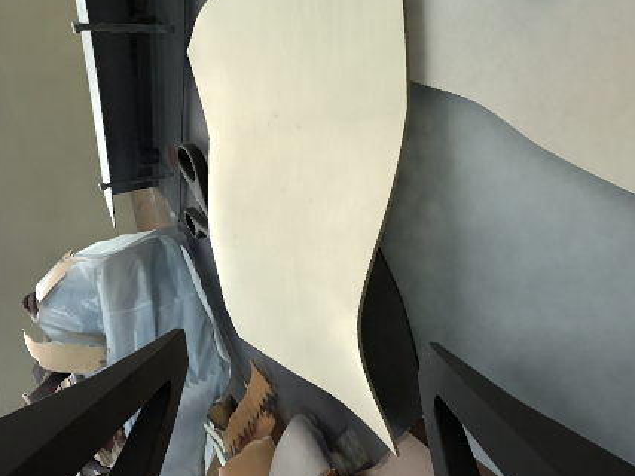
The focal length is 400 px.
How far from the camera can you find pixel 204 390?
0.318 meters

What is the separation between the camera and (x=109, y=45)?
12.99 inches

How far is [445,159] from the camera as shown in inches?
4.59

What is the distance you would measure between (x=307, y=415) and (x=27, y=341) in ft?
0.814

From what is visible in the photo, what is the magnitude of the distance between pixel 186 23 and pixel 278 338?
0.722 ft

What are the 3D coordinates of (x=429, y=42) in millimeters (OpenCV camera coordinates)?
(29, -50, 108)

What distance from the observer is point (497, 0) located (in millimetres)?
90

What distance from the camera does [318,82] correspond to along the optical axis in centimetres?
14.5

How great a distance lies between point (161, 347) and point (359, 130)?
3.48 inches

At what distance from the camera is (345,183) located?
5.43 inches

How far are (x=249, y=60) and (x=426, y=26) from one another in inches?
3.84

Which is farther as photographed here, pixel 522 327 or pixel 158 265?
pixel 158 265

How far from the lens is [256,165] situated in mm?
197

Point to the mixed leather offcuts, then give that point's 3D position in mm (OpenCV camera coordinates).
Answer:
(81, 360), at (-186, 97, 301)

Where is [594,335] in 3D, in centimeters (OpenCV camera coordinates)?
(6.2, 2.2, 9.1)

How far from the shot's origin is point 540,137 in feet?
0.284

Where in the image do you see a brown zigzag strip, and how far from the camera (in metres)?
(258, 388), 0.273 metres

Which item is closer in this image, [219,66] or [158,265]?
[219,66]

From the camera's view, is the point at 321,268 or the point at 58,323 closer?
the point at 321,268
